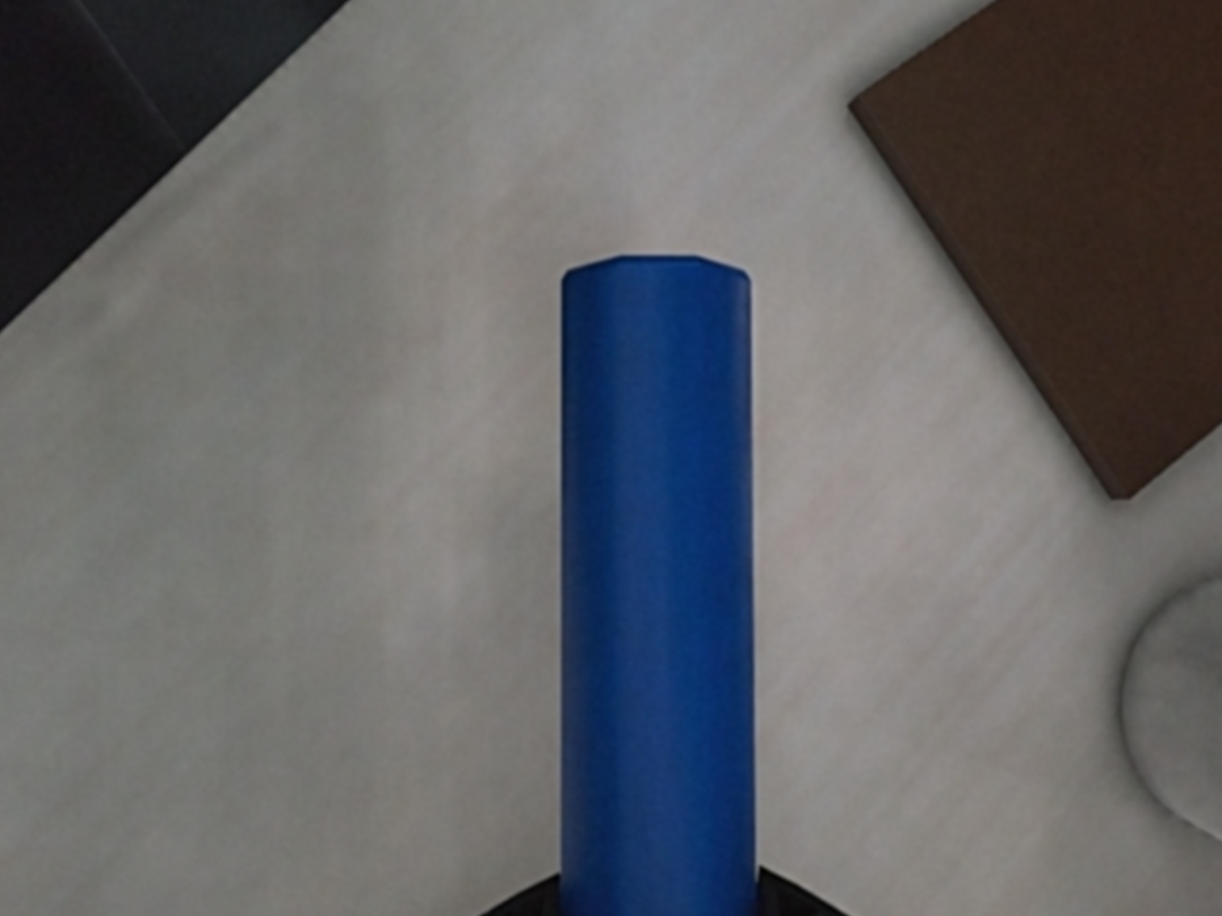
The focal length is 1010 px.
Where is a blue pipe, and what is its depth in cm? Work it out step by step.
Location: (636, 880)
Opposite edges: (561, 630), (754, 630)
Apparent span = 754 - 561 = 193 px
Physical span ≈ 2.2 cm
Distance = focal length * physical span / apparent span = 1010 * 2.2 / 193 = 11.5 cm
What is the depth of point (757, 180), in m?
0.204
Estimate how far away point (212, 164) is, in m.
0.186
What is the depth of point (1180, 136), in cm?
21.5
